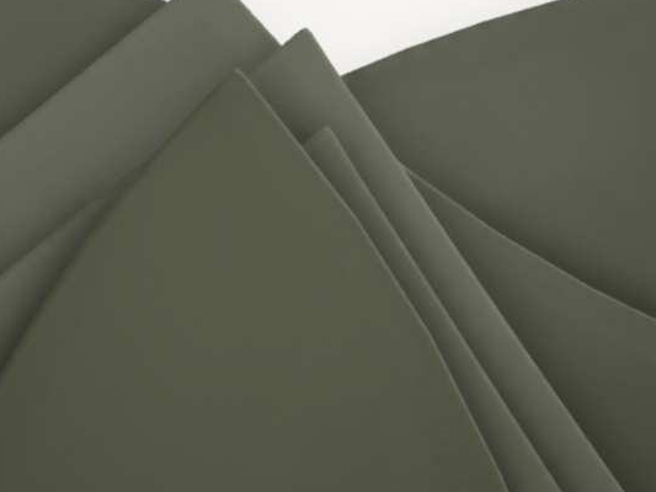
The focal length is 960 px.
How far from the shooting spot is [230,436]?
0.111 meters

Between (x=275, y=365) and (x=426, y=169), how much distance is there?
7.6 centimetres

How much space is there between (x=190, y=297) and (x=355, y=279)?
21 millimetres

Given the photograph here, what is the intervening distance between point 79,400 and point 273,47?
0.084m

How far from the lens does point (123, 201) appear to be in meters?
0.124

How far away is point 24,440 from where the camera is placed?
11.0cm

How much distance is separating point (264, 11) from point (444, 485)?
0.125 m

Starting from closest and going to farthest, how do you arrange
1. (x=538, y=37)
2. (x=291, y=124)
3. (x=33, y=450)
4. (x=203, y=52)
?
(x=33, y=450) < (x=291, y=124) < (x=203, y=52) < (x=538, y=37)

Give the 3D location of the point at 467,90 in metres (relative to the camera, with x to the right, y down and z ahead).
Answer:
(0.027, -0.031, 0.190)

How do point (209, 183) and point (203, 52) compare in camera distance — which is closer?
point (209, 183)

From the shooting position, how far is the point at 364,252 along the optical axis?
0.122m

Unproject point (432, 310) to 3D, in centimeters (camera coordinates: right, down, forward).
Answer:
(1.4, 0.9, 12.8)

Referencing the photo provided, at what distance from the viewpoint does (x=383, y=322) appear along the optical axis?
11.8 cm

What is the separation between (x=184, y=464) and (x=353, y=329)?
0.086 ft

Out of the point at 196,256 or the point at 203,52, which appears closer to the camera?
the point at 196,256

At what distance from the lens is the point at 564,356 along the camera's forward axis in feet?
0.519

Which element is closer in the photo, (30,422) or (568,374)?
(30,422)

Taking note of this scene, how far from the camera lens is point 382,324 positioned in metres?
0.118

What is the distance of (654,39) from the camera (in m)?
0.199

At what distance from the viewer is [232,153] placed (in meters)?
0.129

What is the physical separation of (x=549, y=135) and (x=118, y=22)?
0.281 feet

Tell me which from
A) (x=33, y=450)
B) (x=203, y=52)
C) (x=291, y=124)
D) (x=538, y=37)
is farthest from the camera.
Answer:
(x=538, y=37)

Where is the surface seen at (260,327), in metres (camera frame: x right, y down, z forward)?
(-0.008, 0.010, 0.117)
